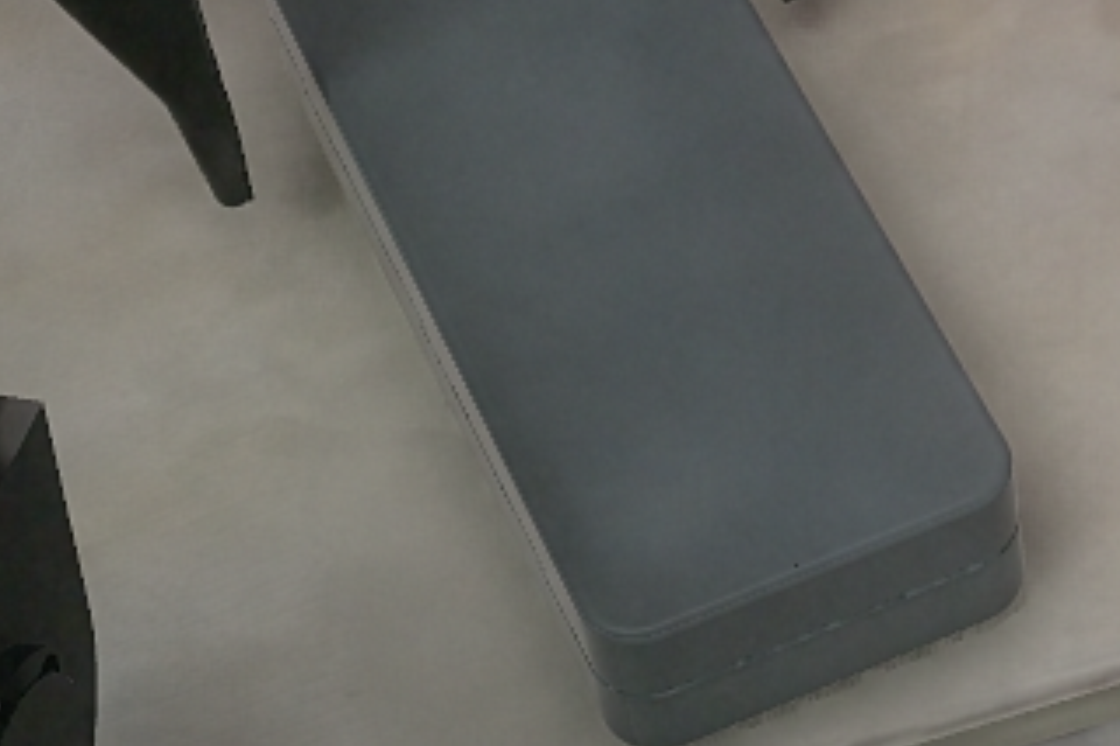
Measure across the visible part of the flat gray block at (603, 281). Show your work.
Real size ≈ 7.1 cm
Edges: (431, 367), (843, 164)
Size in pixels = √((843 − 431)² + (367 − 164)²) = 459 px
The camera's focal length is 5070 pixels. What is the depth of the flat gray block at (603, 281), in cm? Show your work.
Distance = focal length × real size / size in pixels = 5070 × 7.1 / 459 = 78.4 cm
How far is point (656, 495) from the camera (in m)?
0.75
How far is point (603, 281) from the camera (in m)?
0.77
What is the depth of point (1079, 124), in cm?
82.6
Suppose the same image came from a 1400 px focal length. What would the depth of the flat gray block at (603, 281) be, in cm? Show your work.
Distance = focal length × real size / size in pixels = 1400 × 7.1 / 459 = 21.7 cm
